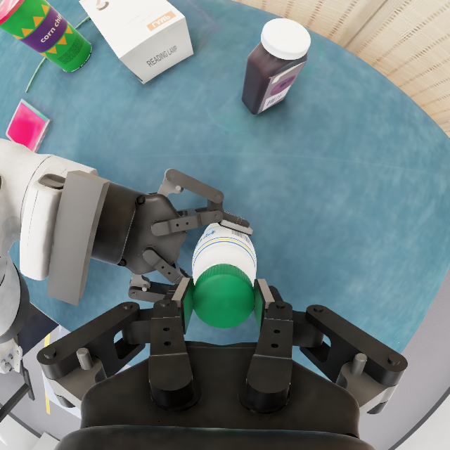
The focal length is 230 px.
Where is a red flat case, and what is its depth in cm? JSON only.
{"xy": [30, 119], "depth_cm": 30.2}
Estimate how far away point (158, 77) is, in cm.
30.4
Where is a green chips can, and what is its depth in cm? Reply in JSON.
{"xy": [60, 44], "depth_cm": 21.7}
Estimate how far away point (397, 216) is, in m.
0.330
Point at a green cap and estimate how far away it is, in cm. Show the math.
Pixel: (221, 290)
Opposite edges: (192, 296), (255, 296)
Span in pixels = 255 − 192 = 63 px
Actual span ≈ 4.0 cm
Depth = focal length × actual span / span in pixels = 230 × 4.0 / 63 = 14.6 cm
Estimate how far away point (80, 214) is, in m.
0.122
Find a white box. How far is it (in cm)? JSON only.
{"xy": [139, 40], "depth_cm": 21.3}
